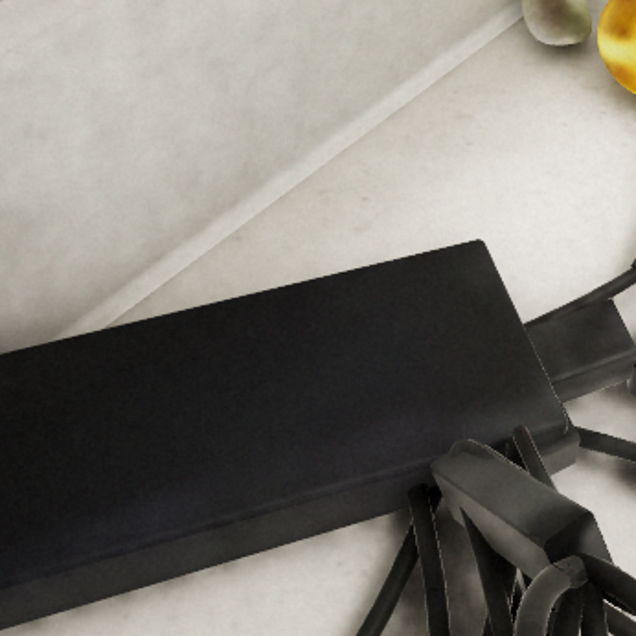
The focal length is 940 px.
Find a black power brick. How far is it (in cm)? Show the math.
Position in the image: (425, 350)
Opposite edges: (256, 292), (324, 532)
Span in pixels = √((324 - 256)² + (532 - 292)²) = 249 px
Actual span ≈ 7.6 cm
Distance = focal length × actual span / span in pixels = 940 × 7.6 / 249 = 28.7 cm
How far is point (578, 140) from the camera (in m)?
0.36
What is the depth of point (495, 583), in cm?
23.6
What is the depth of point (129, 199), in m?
0.30
